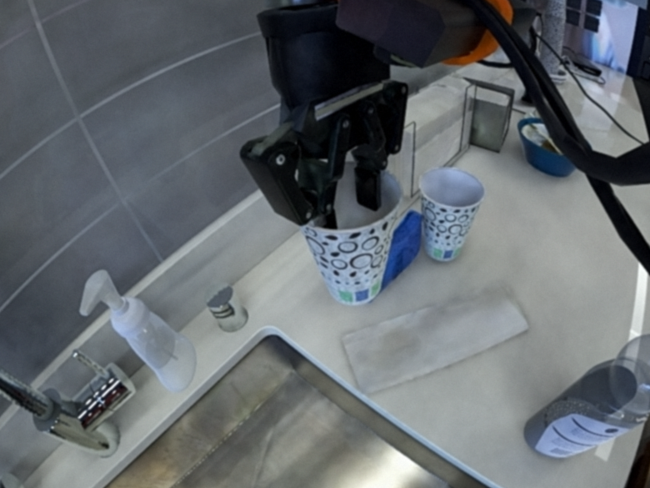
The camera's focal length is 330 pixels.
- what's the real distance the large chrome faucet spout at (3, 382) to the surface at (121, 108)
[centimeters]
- ~28.6cm.
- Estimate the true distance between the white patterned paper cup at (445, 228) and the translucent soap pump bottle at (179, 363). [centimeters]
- ~36.4cm.
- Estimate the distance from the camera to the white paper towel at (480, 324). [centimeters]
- ~37.9cm.
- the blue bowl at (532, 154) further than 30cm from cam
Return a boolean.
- True
